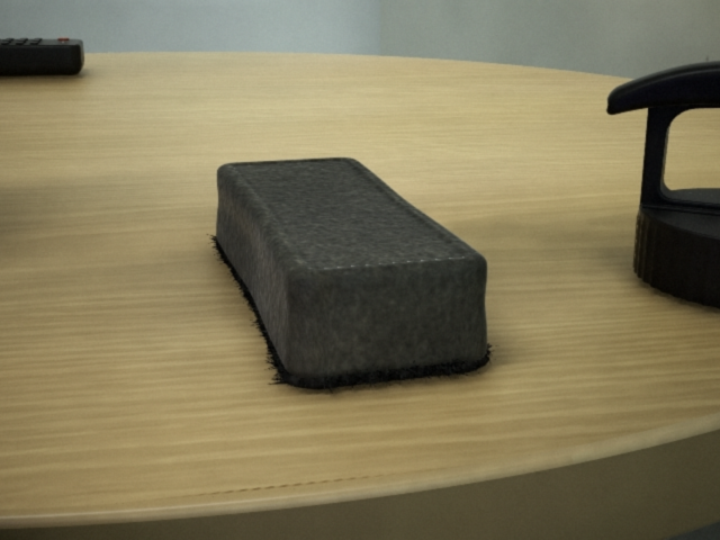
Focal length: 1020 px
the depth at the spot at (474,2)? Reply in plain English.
Approximately 105.7 cm.
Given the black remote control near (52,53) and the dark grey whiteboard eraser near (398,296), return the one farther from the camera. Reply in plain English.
I think the black remote control.
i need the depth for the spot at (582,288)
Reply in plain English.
Approximately 31.3 cm.
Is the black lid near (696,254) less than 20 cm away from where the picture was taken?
No.
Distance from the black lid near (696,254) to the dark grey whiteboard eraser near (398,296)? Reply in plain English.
Close to 10.4 cm.
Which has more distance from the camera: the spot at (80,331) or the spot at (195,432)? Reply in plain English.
The more distant is the spot at (80,331).
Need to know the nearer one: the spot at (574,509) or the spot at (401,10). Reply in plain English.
Should be the spot at (574,509).
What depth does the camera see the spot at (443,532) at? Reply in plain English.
Looks like 20.7 cm.
